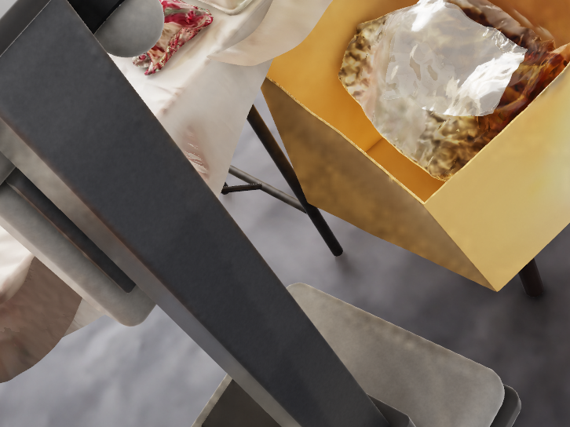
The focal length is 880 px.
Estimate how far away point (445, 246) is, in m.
1.374
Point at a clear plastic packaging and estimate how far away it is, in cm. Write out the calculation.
Position in the image: (467, 73)
Edge pixels: (422, 109), (473, 20)
Span in the image = √((473 - 422)² + (109 - 20)²) = 103 px
True span ≈ 15.9 cm
Distance from the camera = focal length · true span / span in the image = 880 · 15.9 / 103 = 135.8 cm
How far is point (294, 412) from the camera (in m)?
1.122
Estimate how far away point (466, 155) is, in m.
1.369
